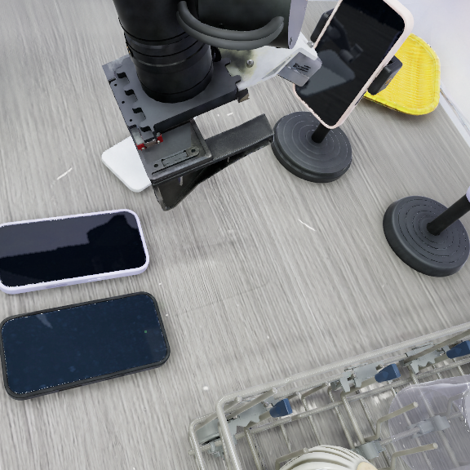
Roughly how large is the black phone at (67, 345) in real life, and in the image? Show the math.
Actual size ≈ 15.1 cm
Edge pixels: (0, 362), (163, 323)
Apparent size = sqrt((163 - 0)^2 + (362 - 323)^2) = 168 px
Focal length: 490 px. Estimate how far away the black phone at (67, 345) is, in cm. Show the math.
Depth = focal length * actual size / apparent size = 490 * 15.1 / 168 = 44.0 cm
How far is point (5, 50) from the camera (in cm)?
63.5
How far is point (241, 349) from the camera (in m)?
0.50
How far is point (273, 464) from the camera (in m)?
0.45
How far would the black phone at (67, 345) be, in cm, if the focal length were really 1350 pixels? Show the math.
Depth = focal length * actual size / apparent size = 1350 * 15.1 / 168 = 121.3 cm
